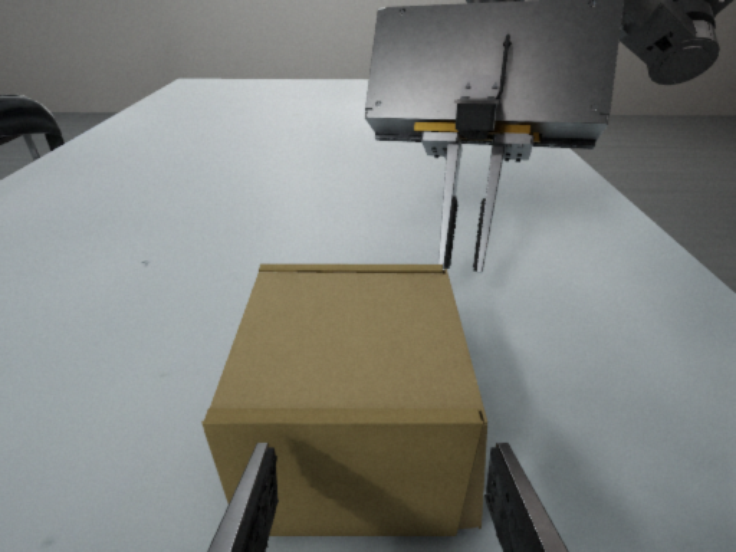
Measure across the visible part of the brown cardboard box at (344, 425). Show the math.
Actual span ≈ 12.9 cm
Edge pixels: (344, 263), (344, 536)
Span in the image = 536 - 263 = 273 px
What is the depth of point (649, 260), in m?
0.398
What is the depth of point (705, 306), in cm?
34.3
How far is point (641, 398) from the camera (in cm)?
26.9
